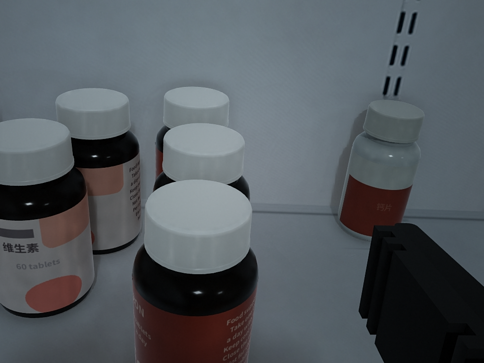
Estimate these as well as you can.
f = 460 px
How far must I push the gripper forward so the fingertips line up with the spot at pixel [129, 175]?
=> ~24.1 centimeters
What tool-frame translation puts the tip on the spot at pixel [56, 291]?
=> Left 8.8 centimeters; down 11.9 centimeters; forward 17.6 centimeters
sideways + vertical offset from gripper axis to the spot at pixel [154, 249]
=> Left 2.1 centimeters; down 5.7 centimeters
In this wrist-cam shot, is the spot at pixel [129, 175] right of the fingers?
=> No
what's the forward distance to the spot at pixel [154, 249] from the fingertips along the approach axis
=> ~11.0 centimeters
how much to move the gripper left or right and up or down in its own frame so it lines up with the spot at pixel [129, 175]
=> Left 5.2 centimeters; down 7.0 centimeters
